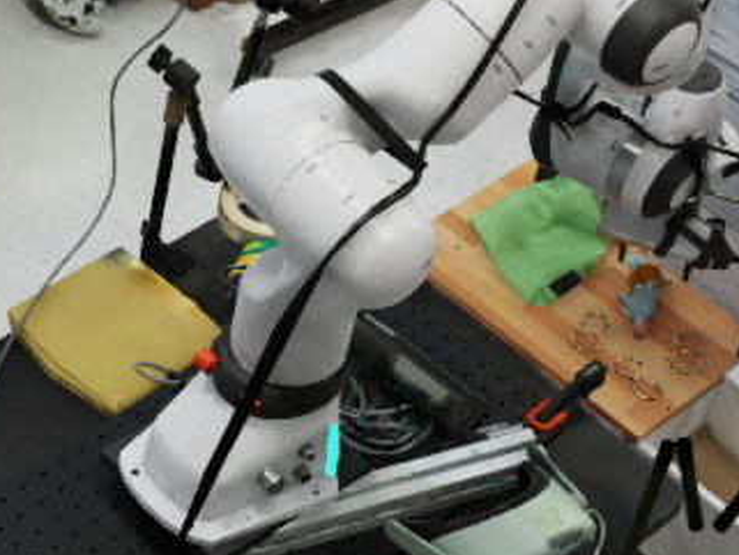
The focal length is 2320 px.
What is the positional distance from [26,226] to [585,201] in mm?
1066

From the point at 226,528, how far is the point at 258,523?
31 mm

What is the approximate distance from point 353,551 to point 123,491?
23.3 cm

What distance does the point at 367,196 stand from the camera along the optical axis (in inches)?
77.62

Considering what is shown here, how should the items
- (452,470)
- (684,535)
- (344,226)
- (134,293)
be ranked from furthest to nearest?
(684,535)
(134,293)
(452,470)
(344,226)

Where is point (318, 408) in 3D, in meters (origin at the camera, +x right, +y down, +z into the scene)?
(-0.047, 0.123, 2.173)

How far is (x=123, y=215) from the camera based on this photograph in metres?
3.618

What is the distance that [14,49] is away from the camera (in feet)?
12.672

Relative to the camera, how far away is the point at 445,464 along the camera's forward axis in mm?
2301

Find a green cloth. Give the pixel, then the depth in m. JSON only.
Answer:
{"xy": [544, 256], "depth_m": 2.831}

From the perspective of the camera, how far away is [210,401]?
2169 mm

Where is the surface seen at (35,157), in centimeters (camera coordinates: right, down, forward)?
(-53.0, -19.0, 368.1)

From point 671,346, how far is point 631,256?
12.4 cm

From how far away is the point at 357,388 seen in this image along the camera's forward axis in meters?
2.403

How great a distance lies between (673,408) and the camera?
8.832ft

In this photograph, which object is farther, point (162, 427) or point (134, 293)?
point (134, 293)

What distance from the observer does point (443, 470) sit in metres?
2.309

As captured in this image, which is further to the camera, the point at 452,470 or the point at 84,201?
the point at 84,201
